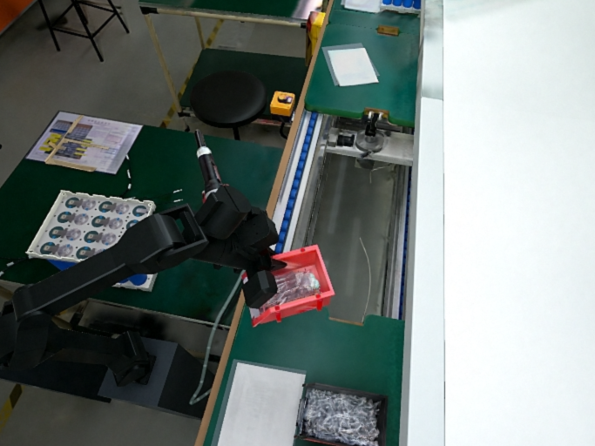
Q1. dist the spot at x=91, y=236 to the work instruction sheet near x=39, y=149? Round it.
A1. 54 cm

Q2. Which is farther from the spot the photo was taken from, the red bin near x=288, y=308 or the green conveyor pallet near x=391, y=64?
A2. The green conveyor pallet

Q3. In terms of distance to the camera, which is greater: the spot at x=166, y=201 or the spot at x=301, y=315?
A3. The spot at x=166, y=201

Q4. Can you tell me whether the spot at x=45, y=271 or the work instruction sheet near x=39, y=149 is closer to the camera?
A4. The spot at x=45, y=271

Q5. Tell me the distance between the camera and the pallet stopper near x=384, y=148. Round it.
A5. 134 cm

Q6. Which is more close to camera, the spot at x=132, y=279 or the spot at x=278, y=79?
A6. The spot at x=132, y=279

